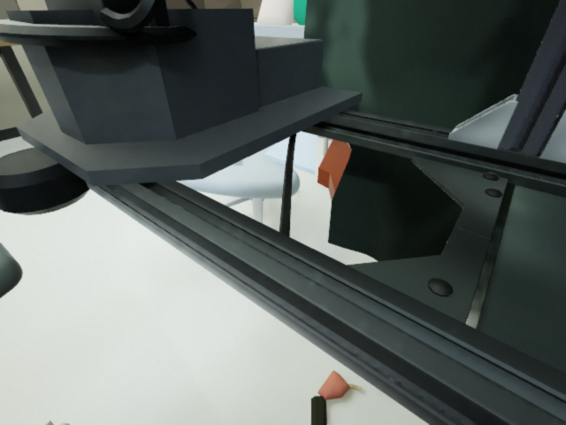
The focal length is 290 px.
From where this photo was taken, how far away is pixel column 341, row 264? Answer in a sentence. Measured from the camera, pixel column 341, row 264 is 9.3 cm away.
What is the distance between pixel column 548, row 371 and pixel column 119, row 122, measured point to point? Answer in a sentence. Pixel column 119, row 122 lies at a distance from pixel column 548, row 371 of about 19.2 cm.
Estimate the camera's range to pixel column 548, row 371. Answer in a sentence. Along the camera's viewing axis, pixel column 548, row 371 is 6.5 cm out.
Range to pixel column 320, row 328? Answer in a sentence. Pixel column 320, row 328 has a depth from the camera of 9.1 cm.
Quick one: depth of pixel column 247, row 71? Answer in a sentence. By my estimate, pixel column 247, row 71 is 18.6 cm from the camera.
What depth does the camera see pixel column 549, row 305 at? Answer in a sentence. The z-distance from the camera to pixel column 549, row 305 is 10.4 cm.
